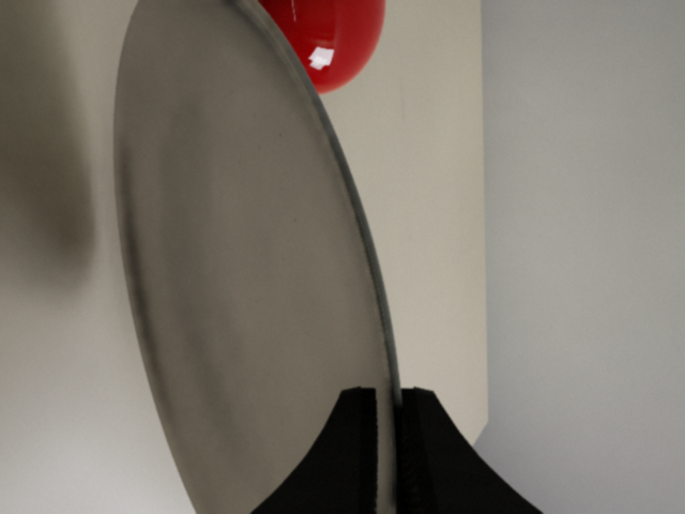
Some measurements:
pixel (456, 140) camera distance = 567 millimetres.
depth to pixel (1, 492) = 261 millimetres.
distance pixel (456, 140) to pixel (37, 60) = 398 millimetres.
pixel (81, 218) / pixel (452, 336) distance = 452 millimetres.
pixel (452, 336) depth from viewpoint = 644 millimetres.
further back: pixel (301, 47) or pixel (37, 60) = Pixel (301, 47).
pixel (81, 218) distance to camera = 269 millimetres.
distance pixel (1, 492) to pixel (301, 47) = 234 millimetres.
